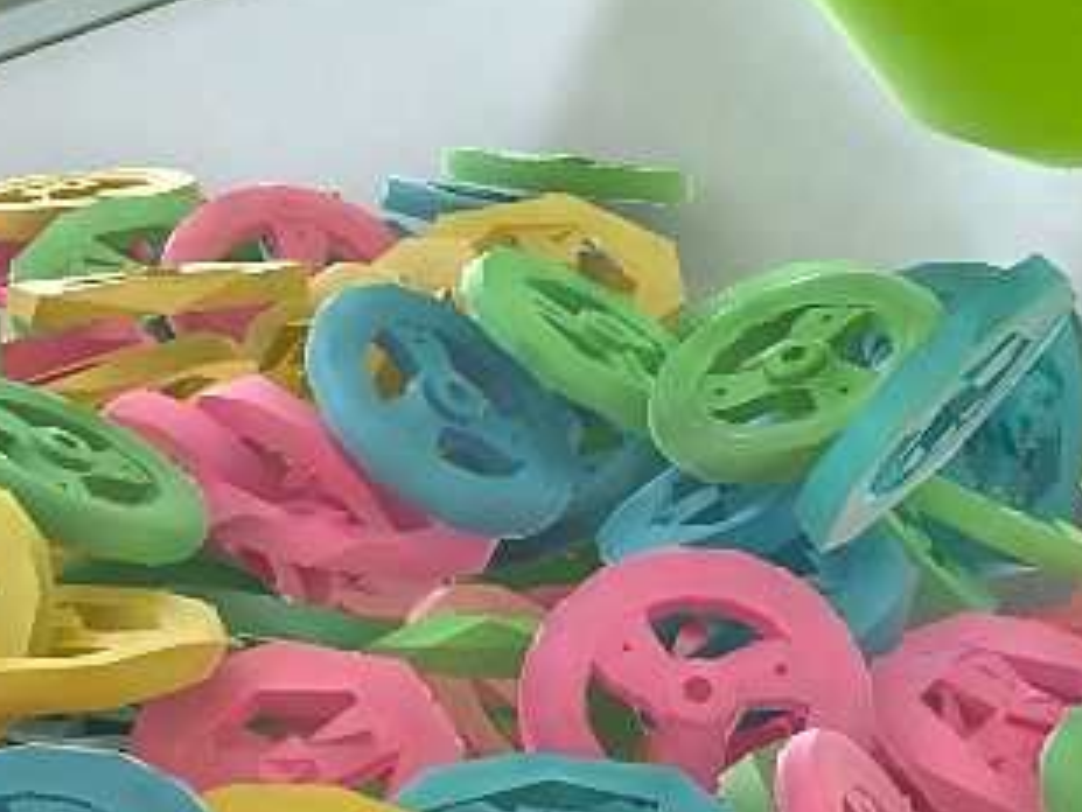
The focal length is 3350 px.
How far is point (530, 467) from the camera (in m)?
0.323
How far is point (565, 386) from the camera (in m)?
0.325
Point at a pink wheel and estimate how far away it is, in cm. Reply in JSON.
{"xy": [698, 715], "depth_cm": 28.5}
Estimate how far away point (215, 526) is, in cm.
31.1
